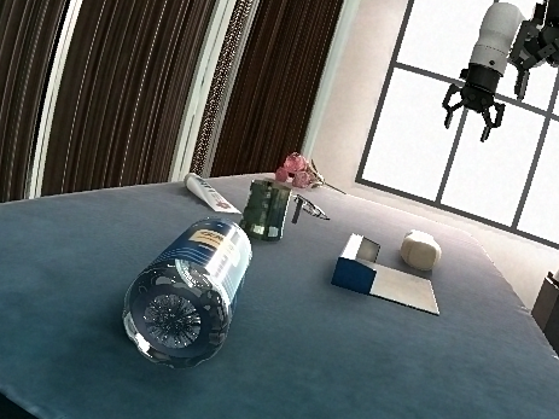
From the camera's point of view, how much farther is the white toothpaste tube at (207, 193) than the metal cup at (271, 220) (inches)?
6.9
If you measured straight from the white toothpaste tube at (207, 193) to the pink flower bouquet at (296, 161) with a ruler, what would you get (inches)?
22.3
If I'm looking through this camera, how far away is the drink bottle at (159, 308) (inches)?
10.6
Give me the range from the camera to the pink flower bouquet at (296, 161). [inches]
53.2
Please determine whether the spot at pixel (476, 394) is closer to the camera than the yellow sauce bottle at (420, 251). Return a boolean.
true
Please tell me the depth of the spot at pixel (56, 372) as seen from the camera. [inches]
9.4
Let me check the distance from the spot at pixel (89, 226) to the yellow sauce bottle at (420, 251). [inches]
19.8
